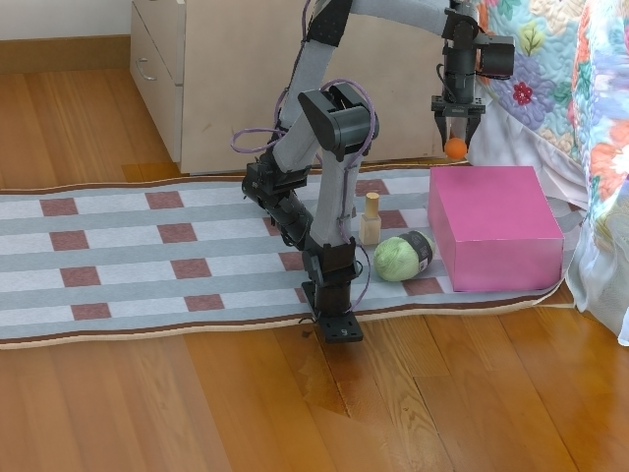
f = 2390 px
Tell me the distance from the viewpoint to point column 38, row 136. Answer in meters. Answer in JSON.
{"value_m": 4.89}

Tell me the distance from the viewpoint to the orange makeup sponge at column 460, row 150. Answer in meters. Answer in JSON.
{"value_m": 4.50}

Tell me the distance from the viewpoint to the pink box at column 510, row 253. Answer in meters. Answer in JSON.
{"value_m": 4.39}

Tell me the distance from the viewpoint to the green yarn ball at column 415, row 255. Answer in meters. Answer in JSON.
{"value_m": 4.42}

